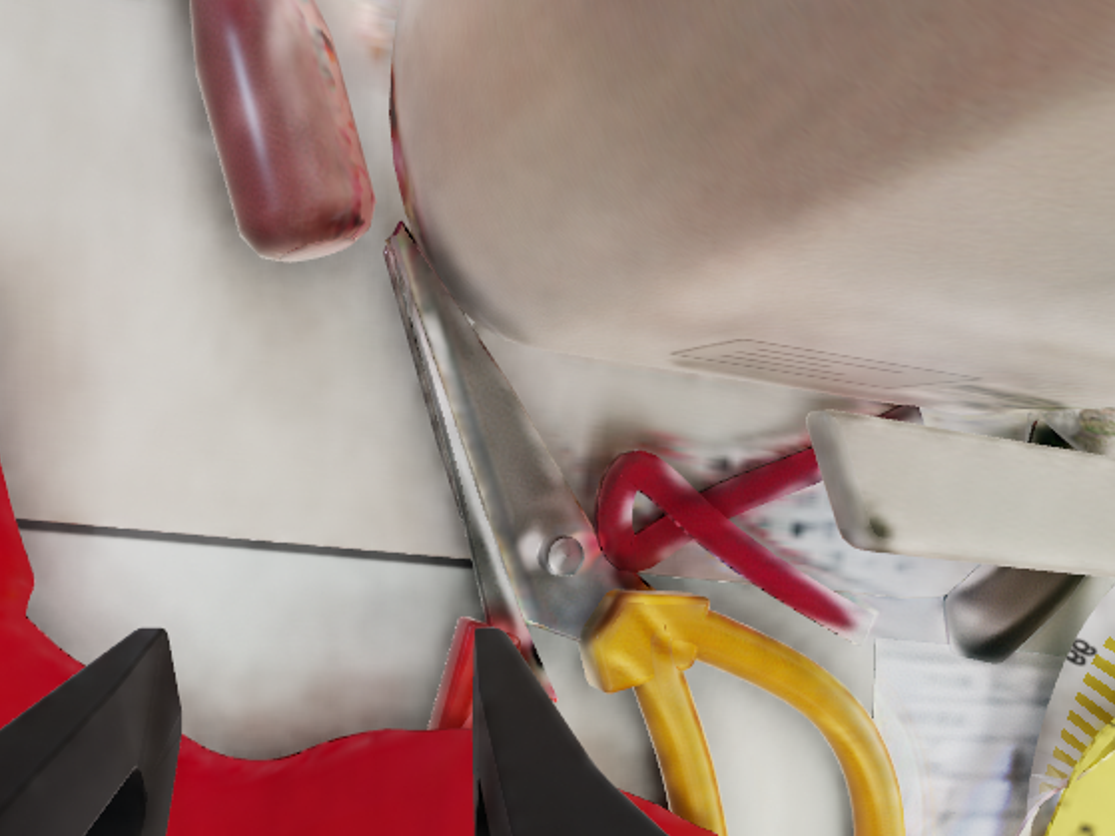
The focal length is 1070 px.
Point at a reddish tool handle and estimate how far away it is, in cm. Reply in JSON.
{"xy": [278, 30], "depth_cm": 15.6}
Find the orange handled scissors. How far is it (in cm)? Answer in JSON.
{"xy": [609, 605], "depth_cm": 18.9}
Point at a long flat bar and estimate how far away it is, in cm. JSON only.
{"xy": [964, 493], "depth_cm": 12.3}
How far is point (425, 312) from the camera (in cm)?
18.1
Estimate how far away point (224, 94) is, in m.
0.158
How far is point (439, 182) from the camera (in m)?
0.163
